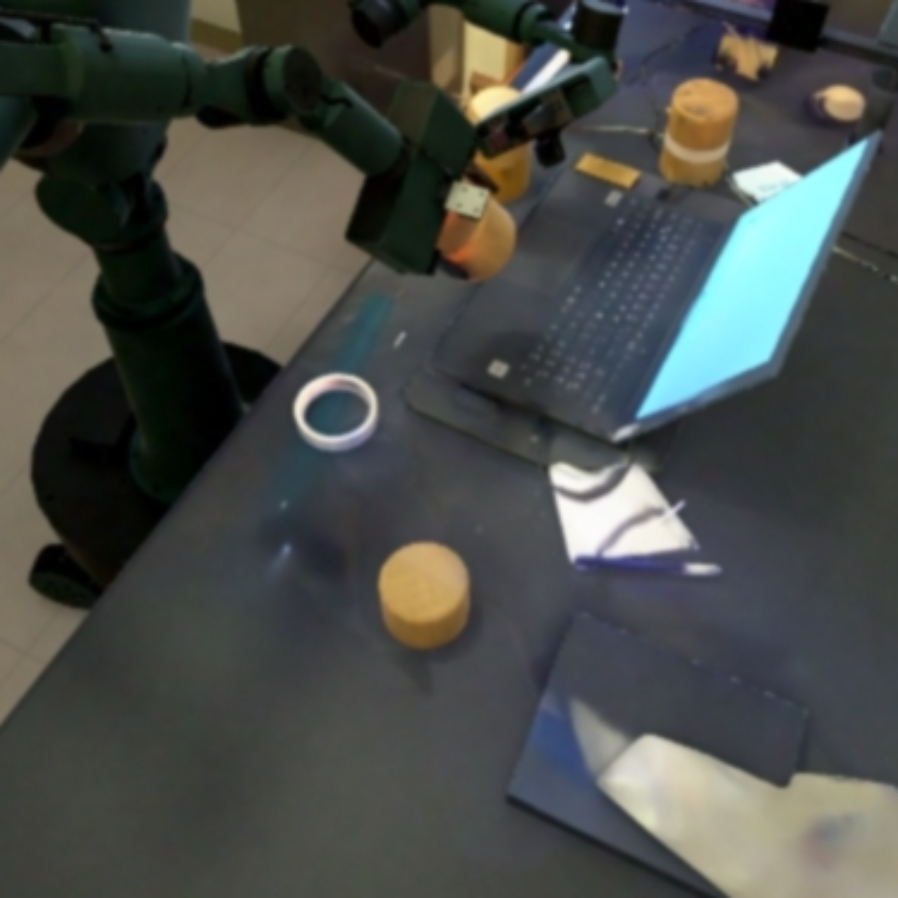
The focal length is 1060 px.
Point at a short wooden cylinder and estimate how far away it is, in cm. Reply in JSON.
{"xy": [432, 571], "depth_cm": 102.9}
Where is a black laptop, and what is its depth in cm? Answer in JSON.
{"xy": [599, 278], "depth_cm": 129.8}
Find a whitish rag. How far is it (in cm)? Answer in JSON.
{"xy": [803, 851], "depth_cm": 90.0}
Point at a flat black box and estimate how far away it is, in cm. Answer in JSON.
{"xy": [592, 721], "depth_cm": 97.9}
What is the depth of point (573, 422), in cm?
116.8
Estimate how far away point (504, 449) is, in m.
1.169
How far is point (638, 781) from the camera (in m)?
0.924
